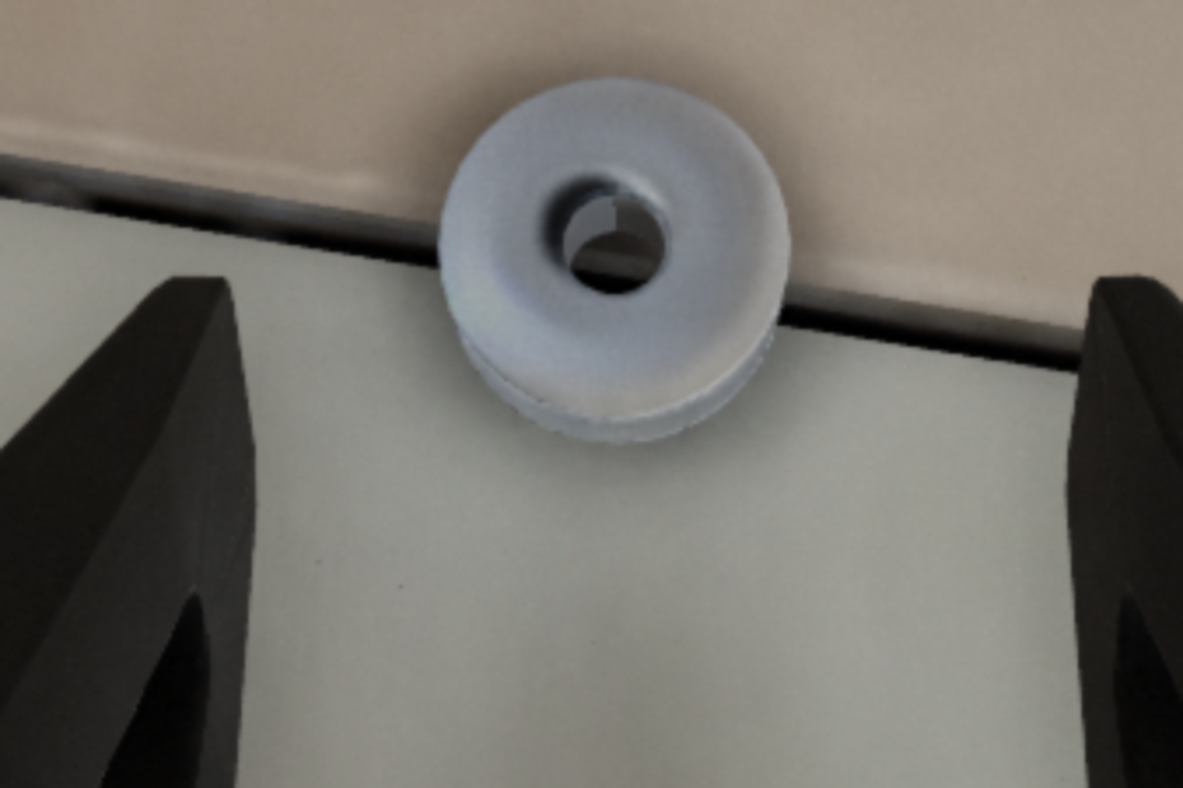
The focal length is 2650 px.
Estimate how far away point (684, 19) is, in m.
0.172
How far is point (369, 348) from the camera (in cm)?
16.5
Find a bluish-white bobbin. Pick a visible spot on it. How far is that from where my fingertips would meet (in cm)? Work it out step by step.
Where the fingertips would meet: pixel (661, 372), depth ≈ 12.6 cm
Bluish-white bobbin: pixel (719, 309), depth ≈ 15.6 cm
Forward = object depth − fingertip depth = 15.6 − 12.6 = 3.0 cm
Right of the fingertips ≈ 0.3 cm
Down from the fingertips ≈ -0.2 cm
Straight-line distance = √(forward² + right² + down²) = √(3.0² + 0.3² + (-0.2)²) = 3.0 cm
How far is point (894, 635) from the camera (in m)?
0.160
